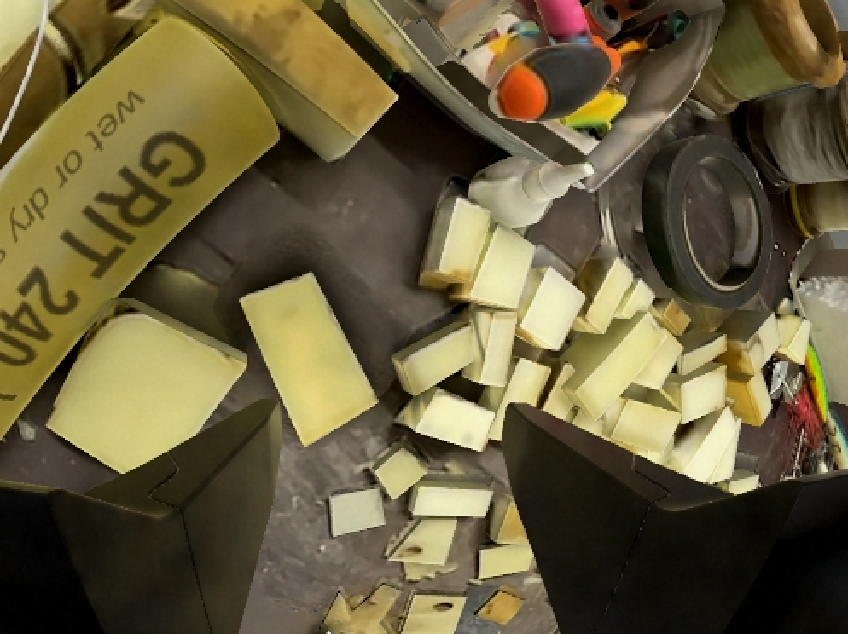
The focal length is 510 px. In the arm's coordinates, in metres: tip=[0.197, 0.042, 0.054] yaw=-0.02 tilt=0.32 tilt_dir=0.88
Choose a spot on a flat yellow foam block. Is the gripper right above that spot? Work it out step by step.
Flat yellow foam block: pixel (278, 316)
Spot straight below the gripper: (321, 359)
Error right in the image ≈ -0.018 m
Error up in the image ≈ 0.019 m
Image right, in the arm's axes = (cos(yaw), sin(yaw)) = (cos(-0.02), sin(-0.02)) = (1.000, -0.020)
Image up, in the arm's axes = (-sin(yaw), cos(yaw)) = (0.020, 1.000)
Move = error right * image right + error up * image up = -0.018 * (1.000, -0.020) + 0.019 * (0.020, 1.000) = (-0.018, 0.019) m
Target = tip + move = (0.197, 0.042) + (-0.018, 0.019) = (0.179, 0.061) m
Distance to move = sqrt((-0.018)^2 + 0.019^2) = 0.026 m
Lined up (within 0.02 m)? 0.026 >= 0.02, so no
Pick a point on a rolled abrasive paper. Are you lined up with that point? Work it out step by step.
Rolled abrasive paper: pixel (118, 190)
Spot straight below the gripper: (321, 359)
Error right in the image ≈ -0.075 m
Error up in the image ≈ 0.063 m
Image right, in the arm's axes = (cos(yaw), sin(yaw)) = (cos(-0.02), sin(-0.02)) = (1.000, -0.020)
Image up, in the arm's axes = (-sin(yaw), cos(yaw)) = (0.020, 1.000)
Move = error right * image right + error up * image up = -0.075 * (1.000, -0.020) + 0.063 * (0.020, 1.000) = (-0.074, 0.065) m
Target = tip + move = (0.197, 0.042) + (-0.074, 0.065) = (0.123, 0.107) m
Distance to move = sqrt((-0.074)^2 + 0.065^2) = 0.098 m
Lined up (within 0.02 m)? 0.098 >= 0.02, so no
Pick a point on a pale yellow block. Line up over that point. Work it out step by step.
Pale yellow block: pixel (623, 338)
Spot straight below the gripper: (321, 359)
Error right in the image ≈ 0.143 m
Error up in the image ≈ 0.012 m
Image right, in the arm's axes = (cos(yaw), sin(yaw)) = (cos(-0.02), sin(-0.02)) = (1.000, -0.020)
Image up, in the arm's axes = (-sin(yaw), cos(yaw)) = (0.020, 1.000)
Move = error right * image right + error up * image up = 0.143 * (1.000, -0.020) + 0.012 * (0.020, 1.000) = (0.143, 0.009) m
Target = tip + move = (0.197, 0.042) + (0.143, 0.009) = (0.340, 0.051) m
Distance to move = sqrt(0.143^2 + 0.009^2) = 0.143 m
Lined up before moving (within 0.02 m)? 0.143 >= 0.02, so no
